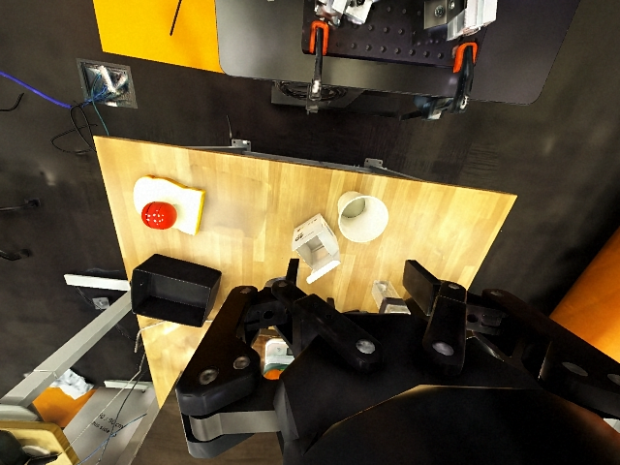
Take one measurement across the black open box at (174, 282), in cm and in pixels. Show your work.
Real size ≈ 15.5 cm
Opposite edges: (165, 320), (180, 259)
Apparent size = √((180 - 165)² + (320 - 259)²) = 63 px
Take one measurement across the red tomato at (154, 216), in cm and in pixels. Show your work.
Real size ≈ 5.2 cm
Opposite edges: (154, 228), (156, 201)
Apparent size = √((156 - 154)² + (228 - 201)²) = 27 px
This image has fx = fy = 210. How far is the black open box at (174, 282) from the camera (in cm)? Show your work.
Distance = focal length · real size / apparent size = 210 · 15.5 / 63 = 51.7 cm
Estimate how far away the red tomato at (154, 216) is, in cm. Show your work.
Distance = focal length · real size / apparent size = 210 · 5.2 / 27 = 40.4 cm
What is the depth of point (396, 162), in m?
1.135
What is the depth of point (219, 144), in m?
1.074
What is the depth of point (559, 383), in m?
0.066
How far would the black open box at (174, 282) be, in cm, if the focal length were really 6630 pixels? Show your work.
Distance = focal length · real size / apparent size = 6630 · 15.5 / 63 = 1631.2 cm
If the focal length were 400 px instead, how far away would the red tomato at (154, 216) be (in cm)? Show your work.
Distance = focal length · real size / apparent size = 400 · 5.2 / 27 = 77.0 cm
